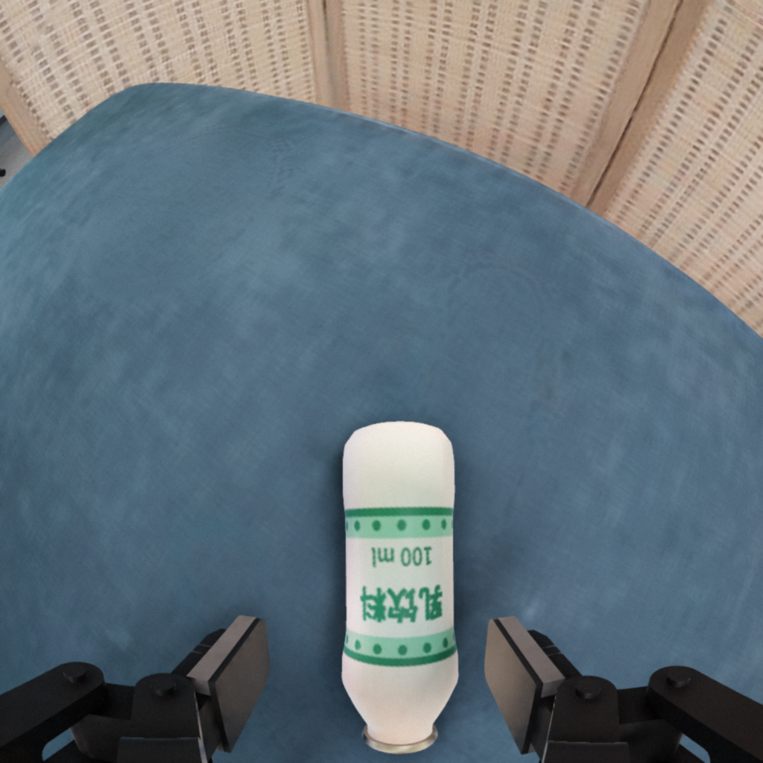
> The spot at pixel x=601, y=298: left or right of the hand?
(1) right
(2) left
(1) right
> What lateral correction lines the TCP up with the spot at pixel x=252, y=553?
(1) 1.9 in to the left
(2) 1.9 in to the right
(1) 1.9 in to the left
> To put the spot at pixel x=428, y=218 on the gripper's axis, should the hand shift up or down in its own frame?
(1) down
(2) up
(2) up
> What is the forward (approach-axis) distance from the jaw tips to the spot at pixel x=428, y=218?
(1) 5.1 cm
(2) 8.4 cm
(2) 8.4 cm
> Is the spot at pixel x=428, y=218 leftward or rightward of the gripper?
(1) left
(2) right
(2) right
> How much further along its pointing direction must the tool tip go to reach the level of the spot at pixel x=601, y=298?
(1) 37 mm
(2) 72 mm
(2) 72 mm
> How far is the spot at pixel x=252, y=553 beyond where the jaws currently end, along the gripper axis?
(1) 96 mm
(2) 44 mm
(2) 44 mm
